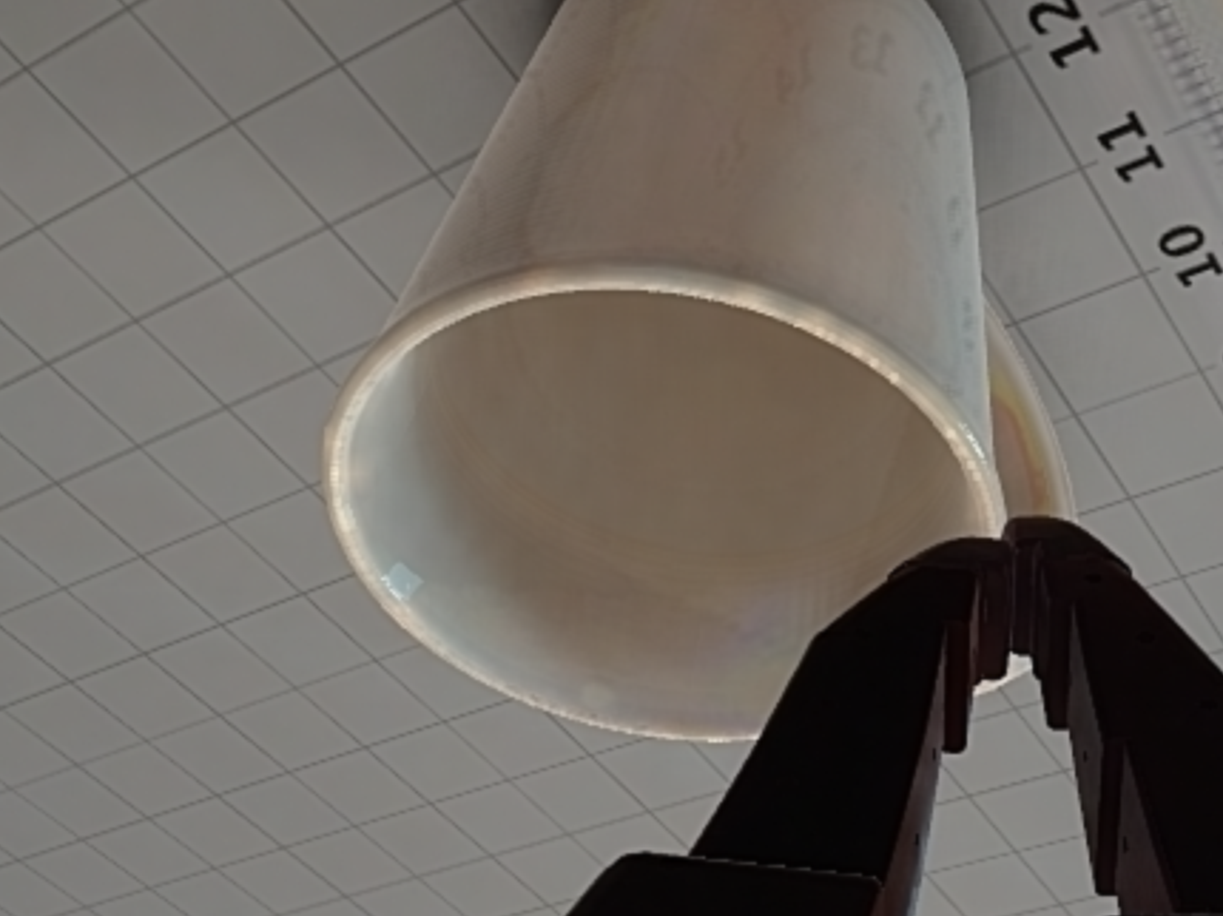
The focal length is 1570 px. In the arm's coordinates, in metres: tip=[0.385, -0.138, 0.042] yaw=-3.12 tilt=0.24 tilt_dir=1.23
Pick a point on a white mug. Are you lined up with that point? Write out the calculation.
White mug: pixel (729, 382)
Where the gripper would land: (920, 48)
Gap right in the picture ~ -0.029 m
Gap up in the picture ~ -0.048 m
Picture right, in the arm's axes = (cos(yaw), sin(yaw)) = (cos(-3.12), sin(-3.12)) = (-1.000, -0.022)
Picture up, in the arm's axes = (-sin(yaw), cos(yaw)) = (0.022, -1.000)
Move = gap right * picture right + gap up * picture up = -0.029 * (-1.000, -0.022) + (-0.048) * (0.022, -1.000) = (0.028, 0.049) m
Goal = tip + move = (0.385, -0.138) + (0.028, 0.049) = (0.413, -0.089) m
Length of the move = sqrt(0.028**2 + 0.049**2) = 0.056 m
Lined up (within 0.02 m)? 0.056 >= 0.02, so no
